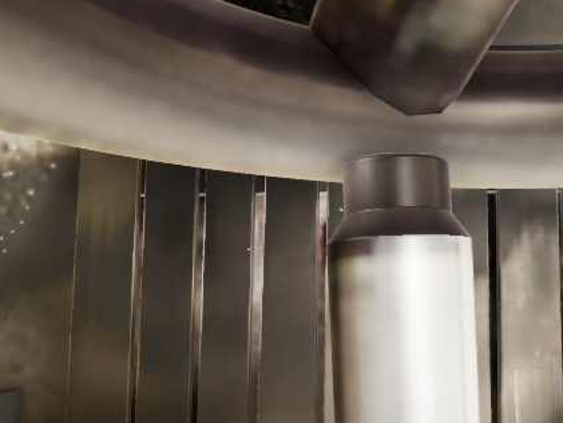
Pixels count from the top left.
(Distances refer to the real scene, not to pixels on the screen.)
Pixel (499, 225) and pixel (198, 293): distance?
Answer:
I'd say 41.7 centimeters.
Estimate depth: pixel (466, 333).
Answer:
Looks like 6.4 centimeters.
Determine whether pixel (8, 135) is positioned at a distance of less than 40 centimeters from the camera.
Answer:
no
